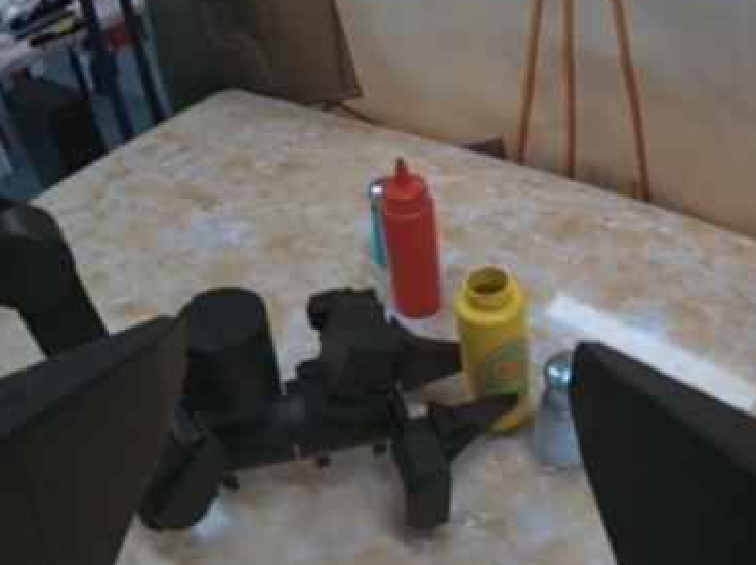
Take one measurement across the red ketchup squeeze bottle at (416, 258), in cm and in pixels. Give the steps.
True size ≈ 4.4 cm
Endpoints: (387, 262), (438, 255)
Apparent size = √((438 − 387)² + (262 − 255)²) = 51 px
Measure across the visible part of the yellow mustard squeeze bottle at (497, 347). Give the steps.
True size ≈ 4.5 cm
Endpoints: (461, 349), (528, 346)
Apparent size = √((528 − 461)² + (349 − 346)²) = 67 px
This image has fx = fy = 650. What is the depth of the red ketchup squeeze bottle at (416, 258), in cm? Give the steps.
Distance = focal length × true size ÷ apparent size = 650 × 4.4 ÷ 51 = 56.1 cm
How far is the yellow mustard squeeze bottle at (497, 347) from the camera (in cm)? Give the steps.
Distance = focal length × true size ÷ apparent size = 650 × 4.5 ÷ 67 = 43.7 cm
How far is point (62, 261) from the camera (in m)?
0.268
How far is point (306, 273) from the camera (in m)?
0.660
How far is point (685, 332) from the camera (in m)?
0.526
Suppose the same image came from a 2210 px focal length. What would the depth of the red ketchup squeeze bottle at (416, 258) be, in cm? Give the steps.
Distance = focal length × true size ÷ apparent size = 2210 × 4.4 ÷ 51 = 190.7 cm
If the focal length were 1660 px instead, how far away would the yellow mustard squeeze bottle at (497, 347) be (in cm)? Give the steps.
Distance = focal length × true size ÷ apparent size = 1660 × 4.5 ÷ 67 = 111.5 cm
